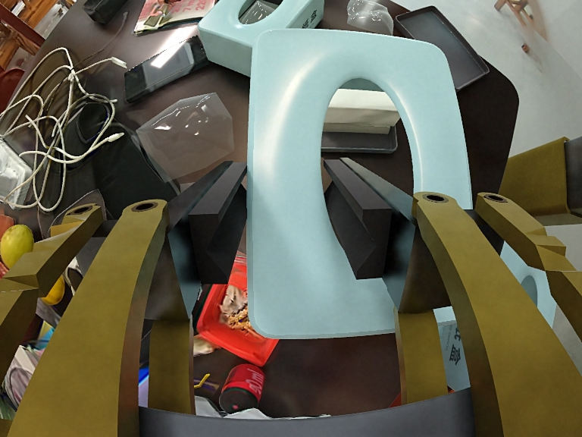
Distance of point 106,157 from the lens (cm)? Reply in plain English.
34.0 centimetres.
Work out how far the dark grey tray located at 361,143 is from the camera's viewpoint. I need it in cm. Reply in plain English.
34.0 centimetres or so.
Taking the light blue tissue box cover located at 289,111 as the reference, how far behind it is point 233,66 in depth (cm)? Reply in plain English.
My estimate is 21.1 centimetres.
